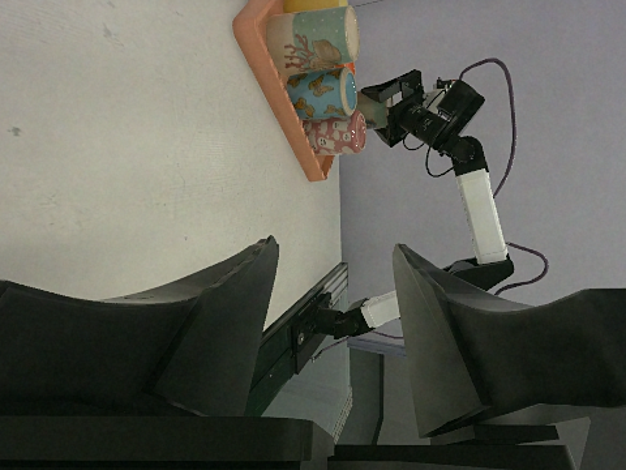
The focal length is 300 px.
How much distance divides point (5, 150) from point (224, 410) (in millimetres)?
290

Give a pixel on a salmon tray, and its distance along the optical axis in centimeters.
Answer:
[253,17], 45.3 centimeters

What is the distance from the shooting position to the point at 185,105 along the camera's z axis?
0.40m

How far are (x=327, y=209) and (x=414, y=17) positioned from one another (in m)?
0.57

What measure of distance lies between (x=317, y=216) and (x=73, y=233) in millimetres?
532

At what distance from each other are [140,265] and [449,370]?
1.212 ft

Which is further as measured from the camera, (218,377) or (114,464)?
(218,377)

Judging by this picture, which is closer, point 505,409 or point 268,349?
point 505,409

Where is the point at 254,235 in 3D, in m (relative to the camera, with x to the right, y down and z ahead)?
(-0.098, 0.001, 0.548)

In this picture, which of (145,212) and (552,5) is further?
(552,5)

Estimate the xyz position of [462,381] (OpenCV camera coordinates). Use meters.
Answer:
(0.034, 0.033, 0.063)

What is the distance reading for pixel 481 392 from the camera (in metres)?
0.06

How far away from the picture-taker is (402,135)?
0.67 meters

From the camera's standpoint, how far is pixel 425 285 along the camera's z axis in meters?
0.09

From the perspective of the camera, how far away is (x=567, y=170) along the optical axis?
69.1 cm

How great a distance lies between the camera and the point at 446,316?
7.2cm

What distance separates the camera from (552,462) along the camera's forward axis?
0.06 metres

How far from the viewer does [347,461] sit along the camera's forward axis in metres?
0.07
